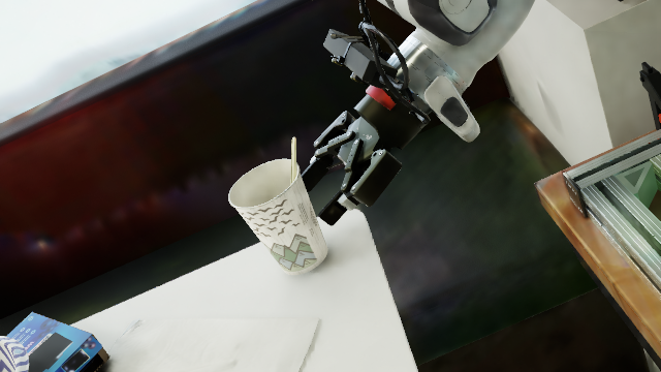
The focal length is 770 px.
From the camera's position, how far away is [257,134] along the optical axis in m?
1.515

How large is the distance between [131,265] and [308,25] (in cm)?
60.4

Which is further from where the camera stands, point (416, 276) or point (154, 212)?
point (154, 212)

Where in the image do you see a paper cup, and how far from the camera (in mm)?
(292, 216), 845 mm

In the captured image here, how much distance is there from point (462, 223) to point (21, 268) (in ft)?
2.985

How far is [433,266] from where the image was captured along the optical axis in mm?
1216

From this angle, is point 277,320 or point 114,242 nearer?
point 277,320

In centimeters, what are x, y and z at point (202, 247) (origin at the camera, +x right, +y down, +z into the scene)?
(-25.2, 12.1, 151.9)

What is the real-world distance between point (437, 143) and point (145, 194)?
0.589 m

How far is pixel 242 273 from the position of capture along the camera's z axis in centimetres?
94.4

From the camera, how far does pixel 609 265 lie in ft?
2.435

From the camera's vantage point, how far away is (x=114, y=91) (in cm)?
148.6

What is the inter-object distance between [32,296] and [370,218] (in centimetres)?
74.4

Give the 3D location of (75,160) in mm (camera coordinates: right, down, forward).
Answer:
(-499, -50, 1507)

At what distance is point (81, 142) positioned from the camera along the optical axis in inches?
58.90

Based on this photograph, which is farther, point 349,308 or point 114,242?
point 114,242

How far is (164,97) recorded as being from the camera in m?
1.479

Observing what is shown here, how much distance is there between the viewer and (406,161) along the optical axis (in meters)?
1.476
